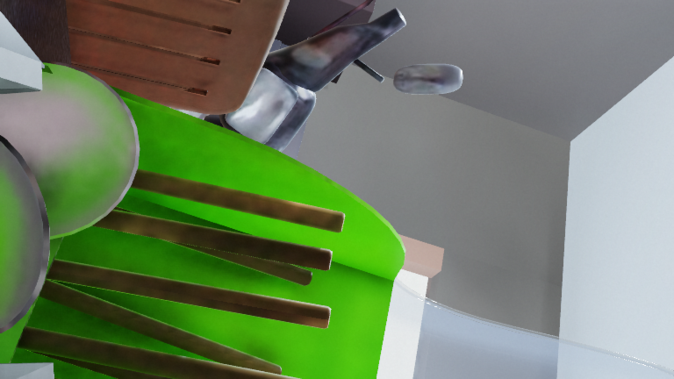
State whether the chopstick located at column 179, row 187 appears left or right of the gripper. Right.
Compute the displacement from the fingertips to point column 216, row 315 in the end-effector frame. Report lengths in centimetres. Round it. 1 cm to the right, 4 cm down, 13 cm forward.
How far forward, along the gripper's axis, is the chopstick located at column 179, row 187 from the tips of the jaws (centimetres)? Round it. 8 cm.
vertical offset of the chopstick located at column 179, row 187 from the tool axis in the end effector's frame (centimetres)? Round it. 1 cm up.
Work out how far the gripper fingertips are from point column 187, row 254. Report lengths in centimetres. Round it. 13 cm.
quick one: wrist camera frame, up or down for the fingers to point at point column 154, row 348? Down.
